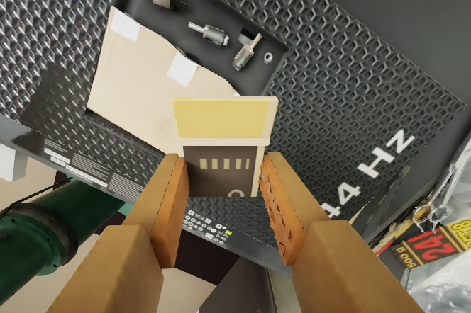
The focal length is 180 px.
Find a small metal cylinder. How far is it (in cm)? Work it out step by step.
Location: (211, 37)
Endpoints: (189, 22), (227, 41)
Apparent span = √((227 − 189)² + (41 − 22)²) = 42 px
Physical span ≈ 2.9 cm
Distance = focal length × physical span ÷ apparent span = 180 × 2.9 ÷ 42 = 12.4 cm
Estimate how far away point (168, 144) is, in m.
0.154
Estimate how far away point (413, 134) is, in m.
0.144
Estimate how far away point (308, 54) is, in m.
0.128
